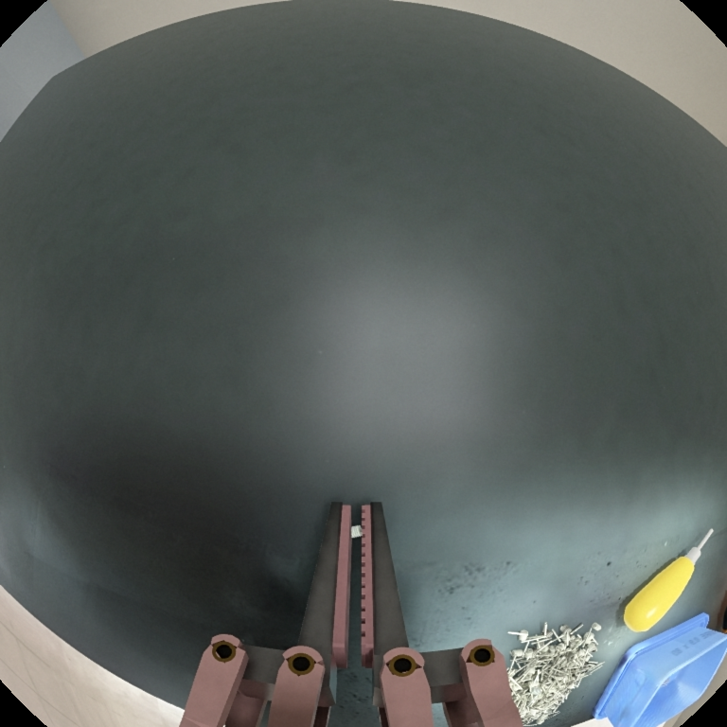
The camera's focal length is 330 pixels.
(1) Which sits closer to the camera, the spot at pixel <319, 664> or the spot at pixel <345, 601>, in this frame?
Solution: the spot at pixel <319, 664>
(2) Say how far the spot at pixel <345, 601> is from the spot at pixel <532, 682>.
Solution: approximately 15.0 cm
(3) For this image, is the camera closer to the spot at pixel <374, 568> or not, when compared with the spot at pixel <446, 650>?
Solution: no
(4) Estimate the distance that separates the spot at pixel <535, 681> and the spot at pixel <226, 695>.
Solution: approximately 17.4 cm
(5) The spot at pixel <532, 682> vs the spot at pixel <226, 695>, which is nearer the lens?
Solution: the spot at pixel <226, 695>
